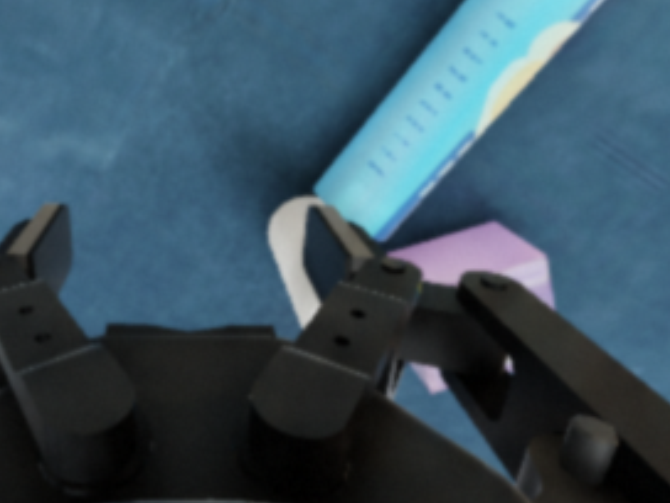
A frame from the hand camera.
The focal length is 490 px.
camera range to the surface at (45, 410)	0.053 m.
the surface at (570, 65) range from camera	0.299 m.
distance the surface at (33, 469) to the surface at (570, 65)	0.312 m.
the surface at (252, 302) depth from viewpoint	0.311 m.
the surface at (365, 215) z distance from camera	0.254 m.
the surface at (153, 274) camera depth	0.284 m.
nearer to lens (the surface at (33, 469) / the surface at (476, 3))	The surface at (33, 469).
